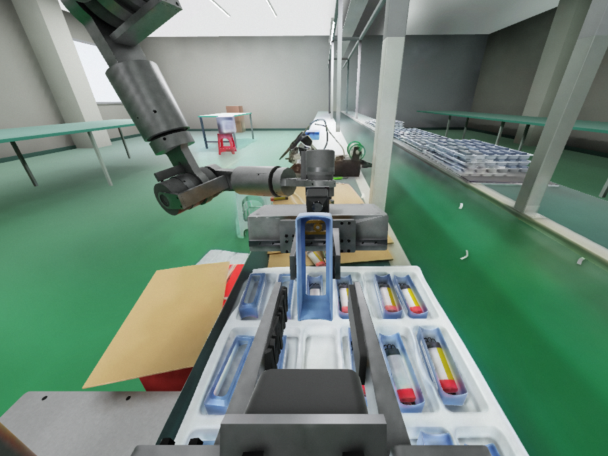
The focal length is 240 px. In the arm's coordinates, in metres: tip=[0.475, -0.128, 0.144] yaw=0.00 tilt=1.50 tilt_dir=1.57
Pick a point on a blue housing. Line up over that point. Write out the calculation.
Blue housing: pixel (306, 304)
Going straight down, the gripper lands at: (320, 442)
Offset right in the image ≈ -0.011 m
Offset up in the image ≈ 0.035 m
Image right, in the arm's axes = (cos(yaw), sin(yaw)) = (cos(0.00), sin(0.00)) = (1.000, 0.000)
Image up, in the arm's axes = (-sin(yaw), cos(yaw)) = (0.000, 1.000)
Move = offset right · image right + offset up · image up = -0.011 · (1.000, 0.000) + 0.035 · (0.000, 1.000) = (-0.011, 0.035) m
Target = tip + move = (0.475, -0.128) + (-0.011, 0.035) = (0.464, -0.093) m
Distance to move = √((-0.011)² + 0.035²) = 0.037 m
Lined up to begin with (within 0.02 m)? 0.037 ≥ 0.02, so no
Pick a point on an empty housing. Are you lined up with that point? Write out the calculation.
Empty housing: pixel (256, 304)
Going straight down, the gripper lands at: (320, 442)
Offset right in the image ≈ -0.096 m
Offset up in the image ≈ 0.147 m
Image right, in the arm's axes = (cos(yaw), sin(yaw)) = (cos(0.00), sin(0.00)) = (1.000, 0.000)
Image up, in the arm's axes = (-sin(yaw), cos(yaw)) = (0.000, 1.000)
Move = offset right · image right + offset up · image up = -0.096 · (1.000, 0.000) + 0.147 · (0.000, 1.000) = (-0.096, 0.147) m
Target = tip + move = (0.475, -0.128) + (-0.096, 0.147) = (0.379, 0.019) m
Distance to move = √((-0.096)² + 0.147²) = 0.176 m
Lined up (within 0.02 m)? 0.176 ≥ 0.02, so no
